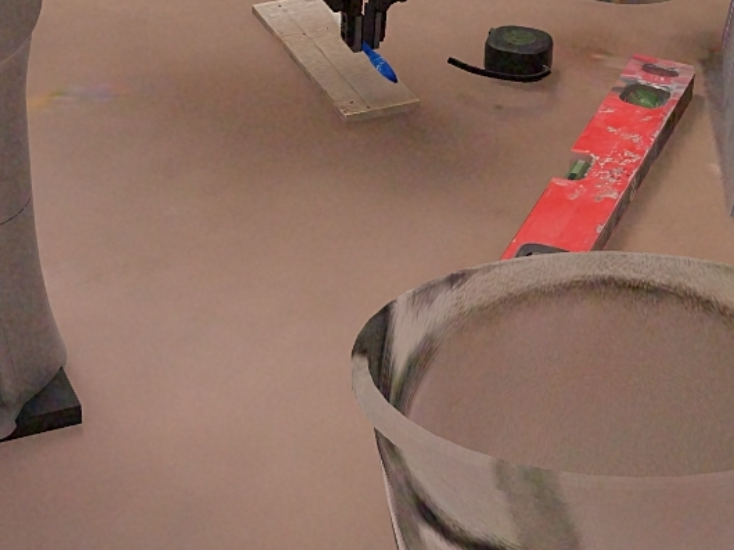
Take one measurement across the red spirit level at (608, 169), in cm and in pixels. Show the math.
Actual size ≈ 6.5 cm
Edges: (572, 146), (638, 189)
Size in the image = √((638 - 572)² + (189 - 146)²) = 79 px
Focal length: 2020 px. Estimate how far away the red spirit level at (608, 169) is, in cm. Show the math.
Depth = focal length × actual size / size in the image = 2020 × 6.5 / 79 = 166.2 cm
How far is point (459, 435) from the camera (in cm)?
124.3
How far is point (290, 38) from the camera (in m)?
1.890
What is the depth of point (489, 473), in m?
1.006
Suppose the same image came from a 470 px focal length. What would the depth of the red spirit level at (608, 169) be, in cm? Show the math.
Depth = focal length × actual size / size in the image = 470 × 6.5 / 79 = 38.7 cm
